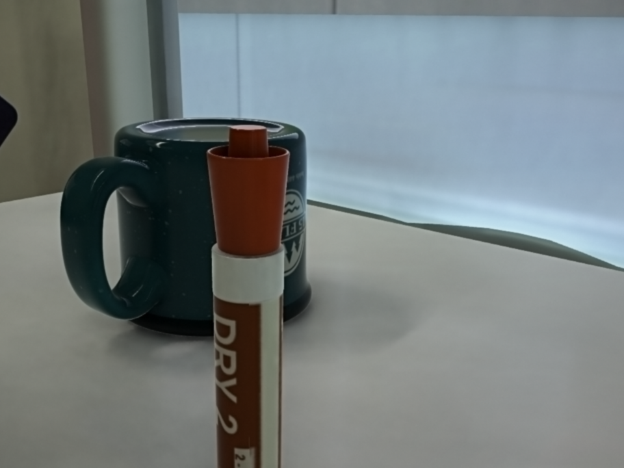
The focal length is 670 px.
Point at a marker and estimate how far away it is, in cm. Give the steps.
Position in the image: (251, 398)
Edges: (214, 355), (282, 355)
Apparent span = 282 - 214 = 68 px
Real span ≈ 1.7 cm
Depth = focal length × real span / apparent span = 670 × 1.7 / 68 = 16.8 cm
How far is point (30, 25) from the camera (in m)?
1.037
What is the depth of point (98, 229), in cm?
28.4
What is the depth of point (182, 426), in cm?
24.9
